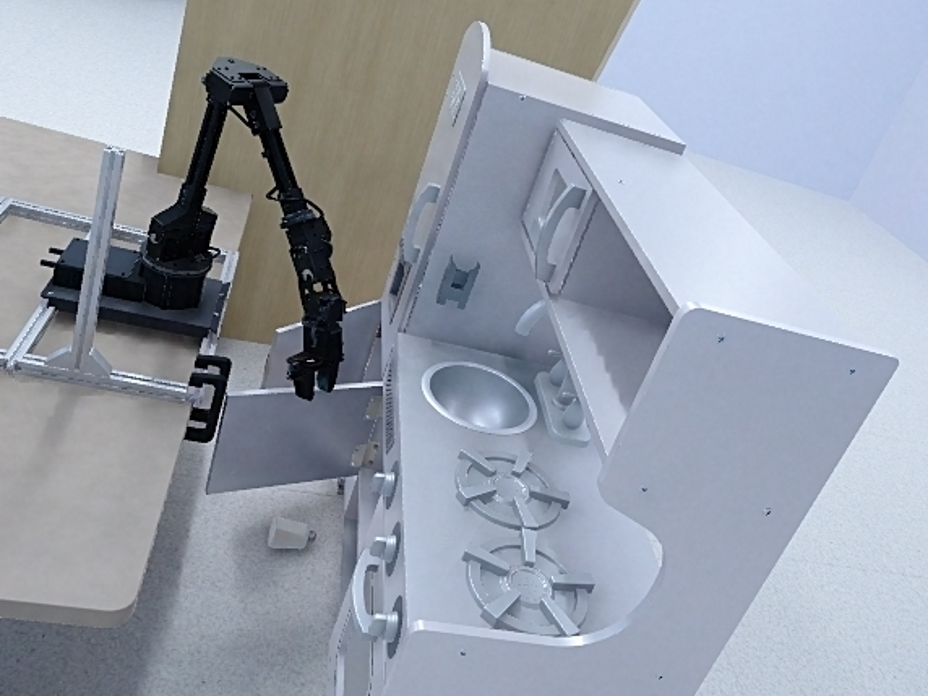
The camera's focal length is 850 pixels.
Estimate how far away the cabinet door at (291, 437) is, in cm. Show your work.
Real span ≈ 23.3 cm
Edges: (215, 443), (371, 432)
Span in the image = √((371 - 215)² + (443 - 432)²) = 156 px
Depth = focal length × real span / span in the image = 850 × 23.3 / 156 = 127.0 cm
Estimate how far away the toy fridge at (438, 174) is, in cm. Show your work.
Real span ≈ 53.1 cm
Edges: (381, 358), (486, 24)
Span in the image = √((486 - 381)² + (358 - 24)²) = 350 px
Depth = focal length × real span / span in the image = 850 × 53.1 / 350 = 129.0 cm
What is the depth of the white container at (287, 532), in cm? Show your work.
Real span ≈ 7.9 cm
Edges: (269, 532), (316, 532)
Span in the image = 316 - 269 = 47 px
Depth = focal length × real span / span in the image = 850 × 7.9 / 47 = 142.9 cm
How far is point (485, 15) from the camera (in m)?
1.721
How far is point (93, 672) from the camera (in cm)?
114.9
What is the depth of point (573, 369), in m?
0.862
